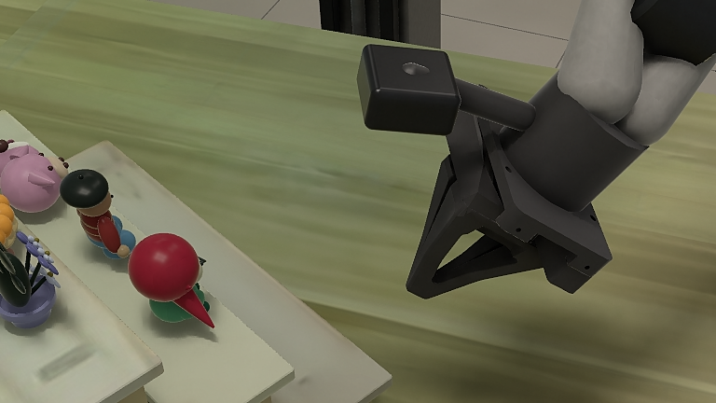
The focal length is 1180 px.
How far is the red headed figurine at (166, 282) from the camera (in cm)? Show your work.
Real span ≈ 3.3 cm
Endpoints: (135, 287), (200, 278)
Apparent span = √((200 - 135)² + (287 - 278)²) = 66 px
Depth = focal length · real span / apparent span = 1180 · 3.3 / 66 = 59.0 cm
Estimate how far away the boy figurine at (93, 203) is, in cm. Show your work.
Real span ≈ 5.2 cm
Endpoints: (72, 171), (127, 255)
Apparent span = √((127 - 72)² + (255 - 171)²) = 100 px
Depth = focal length · real span / apparent span = 1180 · 5.2 / 100 = 61.4 cm
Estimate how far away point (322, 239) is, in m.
0.807
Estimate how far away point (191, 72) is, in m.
0.963
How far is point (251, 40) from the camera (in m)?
0.994
